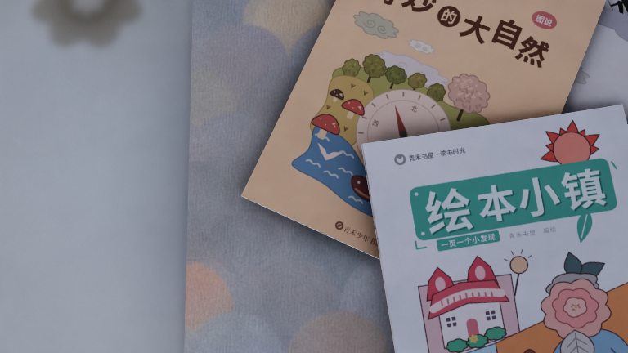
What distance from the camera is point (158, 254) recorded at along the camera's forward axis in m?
0.399

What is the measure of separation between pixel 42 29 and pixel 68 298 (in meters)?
0.195

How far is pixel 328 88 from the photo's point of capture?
1.310 ft

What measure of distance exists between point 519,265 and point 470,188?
0.058 meters

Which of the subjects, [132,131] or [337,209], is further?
[132,131]

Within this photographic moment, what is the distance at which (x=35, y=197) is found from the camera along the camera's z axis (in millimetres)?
405

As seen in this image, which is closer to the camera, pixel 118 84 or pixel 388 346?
pixel 388 346

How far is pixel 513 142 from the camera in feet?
1.234

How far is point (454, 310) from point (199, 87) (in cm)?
23.1

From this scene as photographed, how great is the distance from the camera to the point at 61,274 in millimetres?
397

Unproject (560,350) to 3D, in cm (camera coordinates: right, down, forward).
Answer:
(15.5, 11.0, 36.5)

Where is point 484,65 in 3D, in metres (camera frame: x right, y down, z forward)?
(0.116, -0.076, 0.396)

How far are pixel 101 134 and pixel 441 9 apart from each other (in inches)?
10.04

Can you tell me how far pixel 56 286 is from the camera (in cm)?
39.5

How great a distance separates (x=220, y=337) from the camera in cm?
38.8

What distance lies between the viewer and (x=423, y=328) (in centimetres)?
36.4

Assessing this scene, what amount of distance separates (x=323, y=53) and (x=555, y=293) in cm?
21.9

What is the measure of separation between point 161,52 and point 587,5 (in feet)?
0.985

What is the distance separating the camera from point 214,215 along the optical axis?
15.78 inches

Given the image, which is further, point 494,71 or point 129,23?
point 129,23

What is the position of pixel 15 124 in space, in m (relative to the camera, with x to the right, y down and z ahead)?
(-0.212, -0.037, 0.412)
